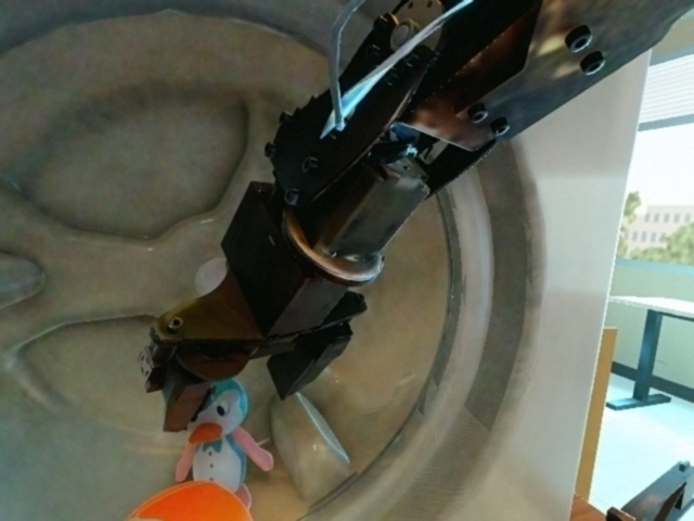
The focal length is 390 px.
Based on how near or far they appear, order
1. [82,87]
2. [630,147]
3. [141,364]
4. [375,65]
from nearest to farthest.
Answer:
[375,65]
[141,364]
[82,87]
[630,147]

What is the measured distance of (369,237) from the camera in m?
0.13

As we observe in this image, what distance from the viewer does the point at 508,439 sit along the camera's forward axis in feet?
0.62

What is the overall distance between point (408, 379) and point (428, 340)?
27 mm

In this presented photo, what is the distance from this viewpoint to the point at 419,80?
8.8 cm

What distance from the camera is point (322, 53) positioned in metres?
0.17

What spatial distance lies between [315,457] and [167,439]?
10.3 cm

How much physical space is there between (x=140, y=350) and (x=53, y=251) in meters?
0.07

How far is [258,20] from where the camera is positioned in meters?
0.15

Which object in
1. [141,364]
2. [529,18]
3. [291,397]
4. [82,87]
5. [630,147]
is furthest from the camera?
[291,397]

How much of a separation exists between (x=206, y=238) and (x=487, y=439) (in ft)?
0.61

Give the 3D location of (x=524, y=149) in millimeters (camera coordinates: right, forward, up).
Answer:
(78, 172, 49)

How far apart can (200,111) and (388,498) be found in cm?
23.8

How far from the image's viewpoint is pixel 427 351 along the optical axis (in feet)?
0.74

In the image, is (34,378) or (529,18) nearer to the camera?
(529,18)

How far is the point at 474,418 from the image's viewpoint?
0.662 feet

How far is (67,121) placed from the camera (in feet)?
0.65

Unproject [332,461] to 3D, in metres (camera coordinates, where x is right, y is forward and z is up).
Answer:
(-0.008, 0.209, -0.108)

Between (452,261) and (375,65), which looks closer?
(375,65)

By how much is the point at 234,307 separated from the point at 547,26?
128mm

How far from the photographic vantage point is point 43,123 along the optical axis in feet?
0.62

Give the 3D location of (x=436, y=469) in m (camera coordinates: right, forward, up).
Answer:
(0.046, 0.200, -0.107)

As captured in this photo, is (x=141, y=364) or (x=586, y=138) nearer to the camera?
(x=141, y=364)
